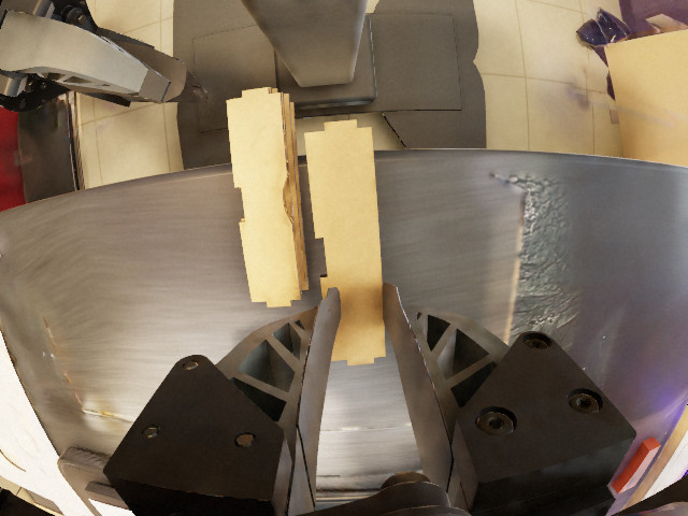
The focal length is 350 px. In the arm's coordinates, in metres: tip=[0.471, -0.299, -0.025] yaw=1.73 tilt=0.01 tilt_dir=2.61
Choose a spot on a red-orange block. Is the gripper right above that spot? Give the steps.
Red-orange block: at (650, 446)
Spot straight below the gripper: (349, 262)
Offset right in the image ~ 0.288 m
Offset up in the image ~ -0.211 m
Image right, in the arm's axes = (cos(yaw), sin(yaw)) = (cos(1.73), sin(1.73)) = (-0.159, 0.987)
Image up, in the arm's axes = (-sin(yaw), cos(yaw)) = (-0.987, -0.159)
Move = offset right * image right + offset up * image up = 0.288 * (-0.159, 0.987) + (-0.211) * (-0.987, -0.159) = (0.162, 0.318) m
New position = tip + move = (0.471, -0.299) + (0.162, 0.318) = (0.633, 0.019) m
Distance to move = sqrt(0.162**2 + 0.318**2) = 0.357 m
Lined up (within 0.02 m)? 0.357 >= 0.02, so no
